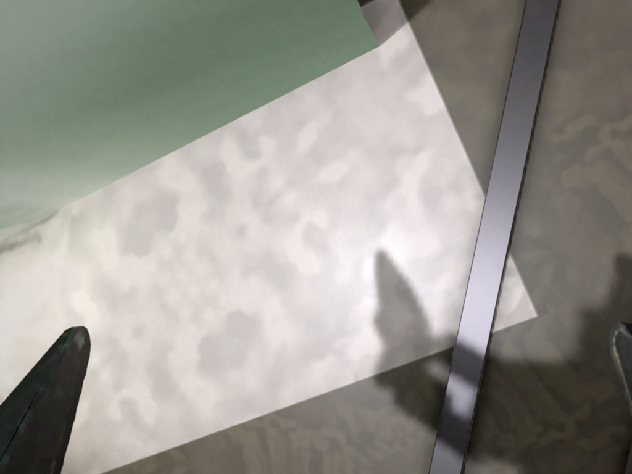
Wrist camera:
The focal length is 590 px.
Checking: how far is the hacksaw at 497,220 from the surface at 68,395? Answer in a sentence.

That's roughly 19.4 centimetres.

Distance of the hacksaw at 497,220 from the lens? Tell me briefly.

25.1 centimetres, roughly.

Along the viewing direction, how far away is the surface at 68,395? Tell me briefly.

10.4 centimetres.

